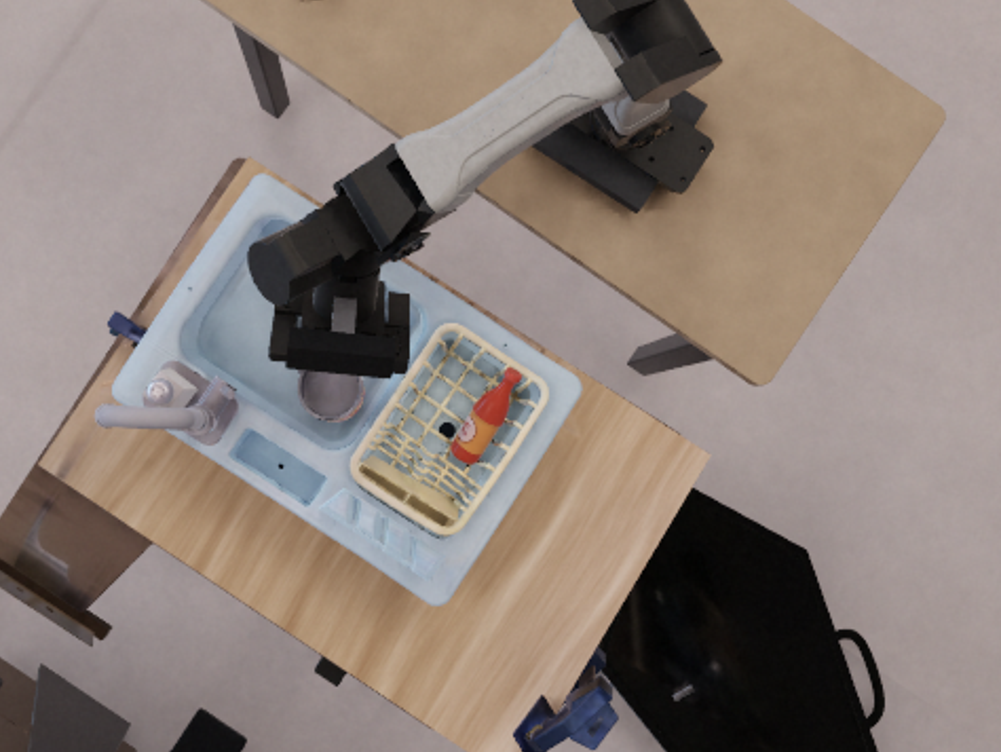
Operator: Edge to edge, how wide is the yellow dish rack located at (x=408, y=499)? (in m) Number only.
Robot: 0.13
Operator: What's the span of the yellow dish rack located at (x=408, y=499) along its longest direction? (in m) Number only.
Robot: 0.18
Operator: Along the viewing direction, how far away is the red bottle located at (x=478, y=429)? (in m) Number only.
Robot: 1.30
